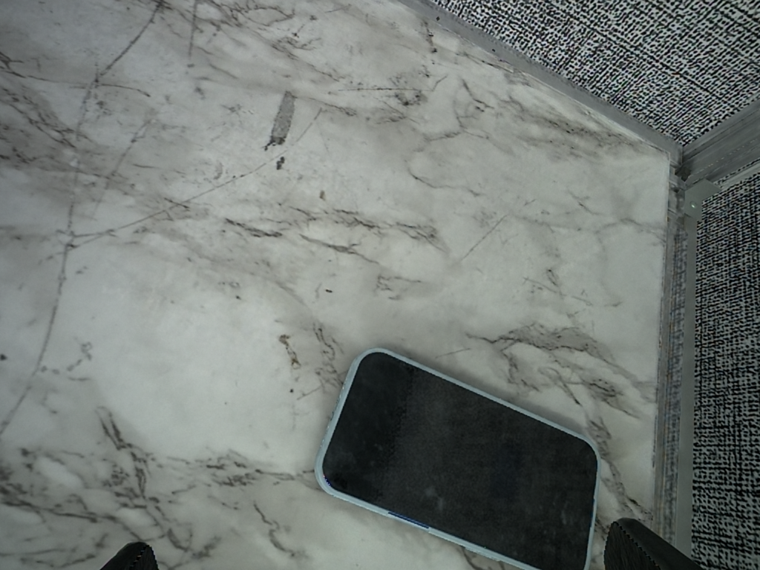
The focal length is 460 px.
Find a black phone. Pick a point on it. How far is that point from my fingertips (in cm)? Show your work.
Where the fingertips would meet: at (386, 552), depth ≈ 9.3 cm
Black phone: at (397, 412), depth ≈ 22.9 cm
Forward = object depth − fingertip depth = 22.9 − 9.3 = 13.6 cm
Right of the fingertips ≈ 0.7 cm
Down from the fingertips ≈ 1.0 cm
Distance = √(forward² + right² + down²) = √(13.6² + 0.7² + 1.0²) = 13.7 cm
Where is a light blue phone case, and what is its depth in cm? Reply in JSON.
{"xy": [326, 488], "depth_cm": 20.8}
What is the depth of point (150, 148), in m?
0.246
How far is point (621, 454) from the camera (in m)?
0.275
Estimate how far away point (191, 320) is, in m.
0.224
